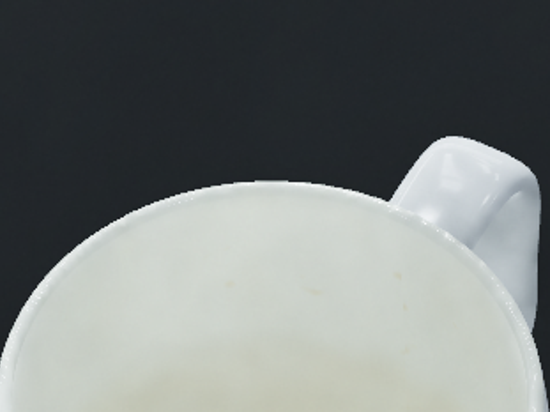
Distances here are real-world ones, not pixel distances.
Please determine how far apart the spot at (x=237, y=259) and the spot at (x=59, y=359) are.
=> It's about 0.033 m.
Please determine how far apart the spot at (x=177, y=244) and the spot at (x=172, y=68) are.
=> It's about 0.132 m.
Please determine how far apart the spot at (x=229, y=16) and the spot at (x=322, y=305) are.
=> It's about 0.130 m.
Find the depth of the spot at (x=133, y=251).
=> Around 0.689 m.
